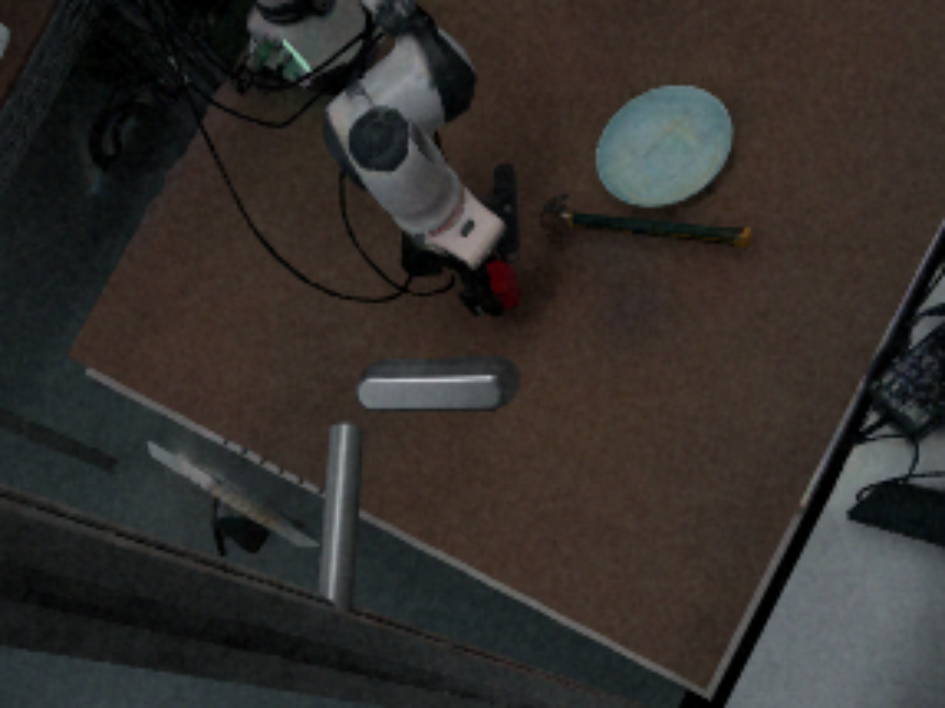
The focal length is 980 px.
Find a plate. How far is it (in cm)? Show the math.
Location: (660, 159)
Edge pixels: (615, 194), (714, 95)
Size in the image = √((714 - 615)² + (194 - 95)²) = 140 px
Physical size ≈ 18.0 cm
Depth = focal length × physical size / size in the image = 980 × 18.0 / 140 = 126.0 cm
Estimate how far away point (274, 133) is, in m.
1.636
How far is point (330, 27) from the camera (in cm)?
152.6
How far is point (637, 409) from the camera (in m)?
1.262
